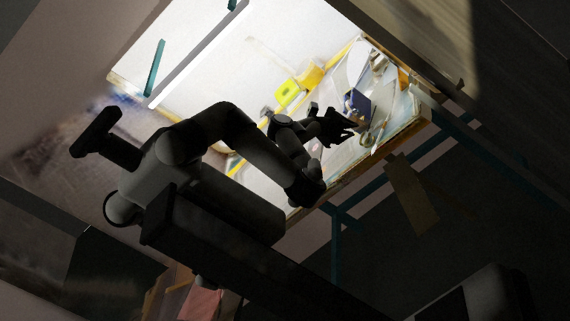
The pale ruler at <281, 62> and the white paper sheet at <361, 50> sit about 0.3 m from each other.
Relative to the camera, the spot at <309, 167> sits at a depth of 1.9 m.
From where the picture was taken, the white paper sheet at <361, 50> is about 2.7 m away.
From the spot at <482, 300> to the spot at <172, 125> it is 1.1 m.
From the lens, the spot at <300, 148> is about 2.0 m away.
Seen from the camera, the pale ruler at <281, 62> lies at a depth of 2.9 m.
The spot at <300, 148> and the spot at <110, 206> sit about 0.5 m from each other.
